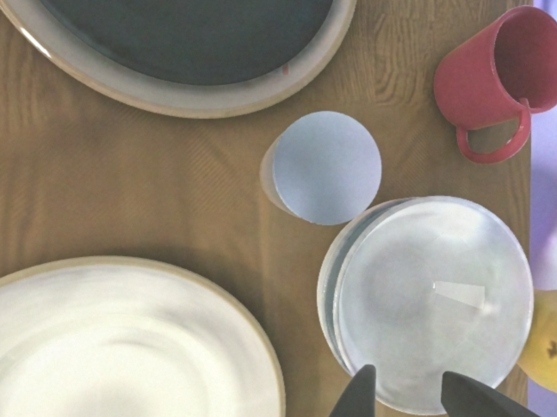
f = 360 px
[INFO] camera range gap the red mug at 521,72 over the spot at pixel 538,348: 69 millimetres.
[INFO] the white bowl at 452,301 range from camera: 292 millimetres.
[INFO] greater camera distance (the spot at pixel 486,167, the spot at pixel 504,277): The spot at pixel 486,167.
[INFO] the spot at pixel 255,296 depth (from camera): 309 millimetres.
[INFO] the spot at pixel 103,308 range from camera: 277 millimetres.
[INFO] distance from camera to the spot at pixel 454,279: 292 millimetres.
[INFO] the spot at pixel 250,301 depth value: 309 millimetres.
